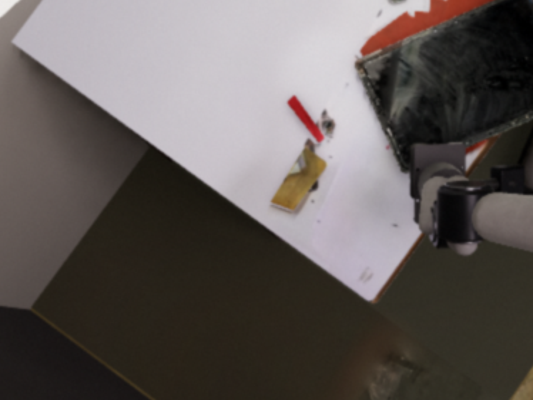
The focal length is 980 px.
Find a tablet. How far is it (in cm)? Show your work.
Pixel: (502, 53)
Opposite edges: (442, 22), (492, 136)
Span in the image = √((492 − 442)² + (136 − 22)²) = 124 px
Physical span ≈ 17.2 cm
Depth = focal length × physical span / span in the image = 980 × 17.2 / 124 = 135.9 cm
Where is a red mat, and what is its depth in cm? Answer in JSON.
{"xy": [458, 3], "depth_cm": 136.0}
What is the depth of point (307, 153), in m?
1.353
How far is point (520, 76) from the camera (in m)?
1.341
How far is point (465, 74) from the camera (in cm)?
134.4
